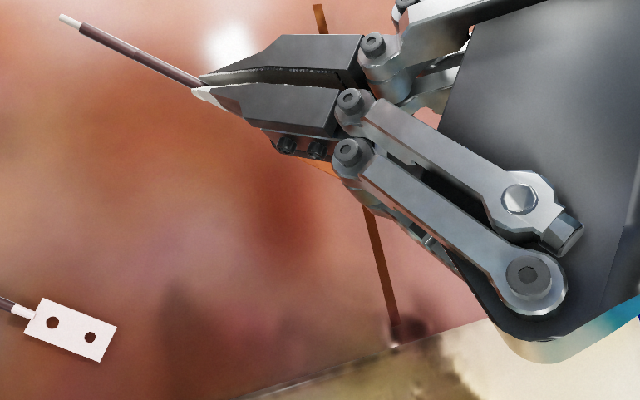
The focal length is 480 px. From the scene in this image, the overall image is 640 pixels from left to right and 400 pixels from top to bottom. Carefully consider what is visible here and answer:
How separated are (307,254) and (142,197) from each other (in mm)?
73

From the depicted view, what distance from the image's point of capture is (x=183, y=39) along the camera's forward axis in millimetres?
212

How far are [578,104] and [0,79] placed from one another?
8.16 inches

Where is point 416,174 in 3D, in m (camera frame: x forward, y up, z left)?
(0.114, 0.006, -0.023)

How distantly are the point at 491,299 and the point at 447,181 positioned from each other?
2.3 centimetres

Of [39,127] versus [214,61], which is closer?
[39,127]

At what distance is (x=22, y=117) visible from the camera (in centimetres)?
19.1

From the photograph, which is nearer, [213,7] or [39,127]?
[39,127]

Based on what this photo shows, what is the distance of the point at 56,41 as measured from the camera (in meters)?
0.199

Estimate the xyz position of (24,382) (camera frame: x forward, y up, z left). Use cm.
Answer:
(17.6, -6.7, 10.8)

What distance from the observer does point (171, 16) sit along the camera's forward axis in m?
0.212

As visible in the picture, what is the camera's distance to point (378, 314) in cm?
21.1

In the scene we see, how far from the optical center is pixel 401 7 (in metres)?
0.111

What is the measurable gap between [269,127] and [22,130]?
125 mm

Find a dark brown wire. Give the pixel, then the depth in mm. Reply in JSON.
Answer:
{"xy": [104, 40], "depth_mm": 148}

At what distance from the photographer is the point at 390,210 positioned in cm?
11.3

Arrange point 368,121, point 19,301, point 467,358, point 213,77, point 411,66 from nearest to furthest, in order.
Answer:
1. point 368,121
2. point 411,66
3. point 213,77
4. point 19,301
5. point 467,358

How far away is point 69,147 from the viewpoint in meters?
0.193
